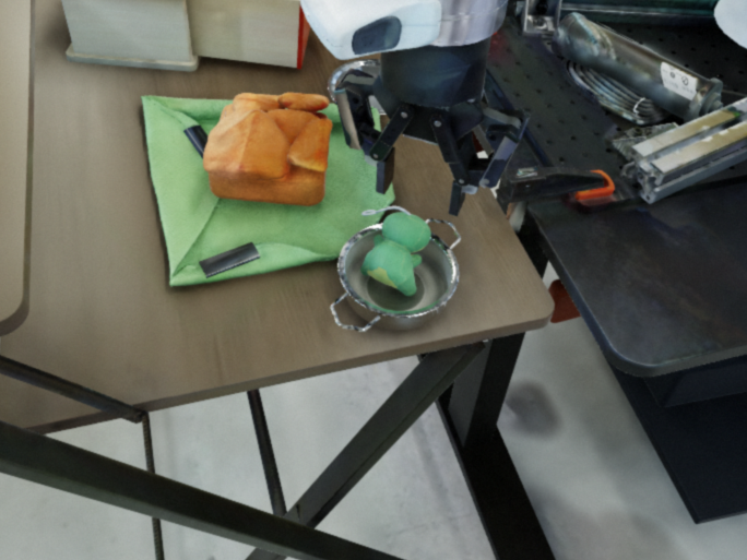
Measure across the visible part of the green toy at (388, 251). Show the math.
Actual size: about 6.4 cm
Opposite edges: (380, 281), (401, 207)
Size in pixels = sqrt((401 - 380)^2 + (281 - 207)^2) = 77 px
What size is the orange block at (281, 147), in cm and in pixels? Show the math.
Actual size: about 11.0 cm
Opposite edges: (207, 140), (328, 152)
Size in pixels = sqrt((328 - 207)^2 + (152 - 140)^2) = 122 px
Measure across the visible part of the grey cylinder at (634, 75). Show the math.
Actual size: about 7.7 cm
Opposite edges: (616, 114), (648, 48)
Size in pixels = sqrt((648 - 616)^2 + (114 - 48)^2) = 73 px
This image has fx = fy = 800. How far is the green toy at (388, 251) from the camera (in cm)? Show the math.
Depth = focal length * actual size / size in pixels = 800 * 6.4 / 77 = 66.5 cm
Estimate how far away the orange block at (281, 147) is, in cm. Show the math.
Depth = focal length * actual size / size in pixels = 800 * 11.0 / 122 = 72.1 cm
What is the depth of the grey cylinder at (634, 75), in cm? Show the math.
Depth = focal length * actual size / size in pixels = 800 * 7.7 / 73 = 84.4 cm
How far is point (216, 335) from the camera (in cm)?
64.3
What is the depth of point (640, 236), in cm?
71.0
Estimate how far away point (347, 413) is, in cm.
136.8
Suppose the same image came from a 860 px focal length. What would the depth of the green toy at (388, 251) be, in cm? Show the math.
Depth = focal length * actual size / size in pixels = 860 * 6.4 / 77 = 71.5 cm
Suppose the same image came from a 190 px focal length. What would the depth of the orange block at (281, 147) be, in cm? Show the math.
Depth = focal length * actual size / size in pixels = 190 * 11.0 / 122 = 17.1 cm
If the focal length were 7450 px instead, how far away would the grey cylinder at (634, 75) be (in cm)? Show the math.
Depth = focal length * actual size / size in pixels = 7450 * 7.7 / 73 = 785.8 cm
